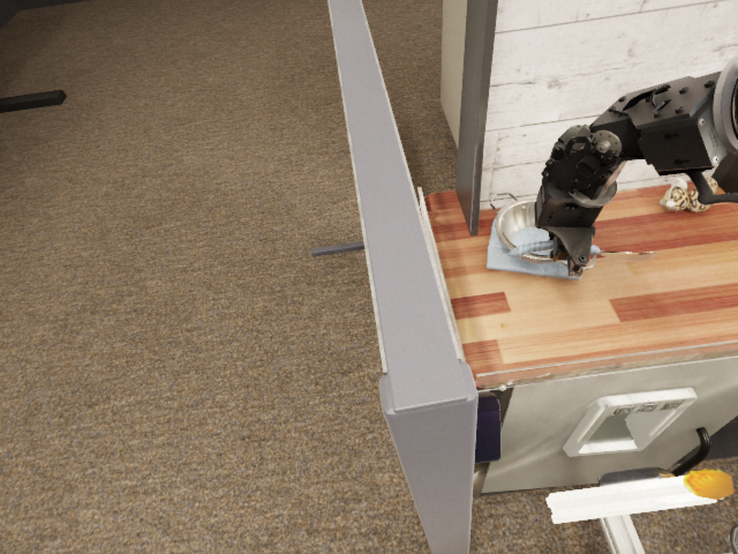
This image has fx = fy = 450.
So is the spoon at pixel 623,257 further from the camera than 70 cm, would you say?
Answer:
nope
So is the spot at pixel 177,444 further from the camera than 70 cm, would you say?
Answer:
yep
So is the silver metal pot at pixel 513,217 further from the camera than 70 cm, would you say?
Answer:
nope
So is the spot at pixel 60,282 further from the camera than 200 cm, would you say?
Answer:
nope
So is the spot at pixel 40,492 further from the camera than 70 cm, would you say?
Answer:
yep
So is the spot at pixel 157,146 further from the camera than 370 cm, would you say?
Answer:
nope
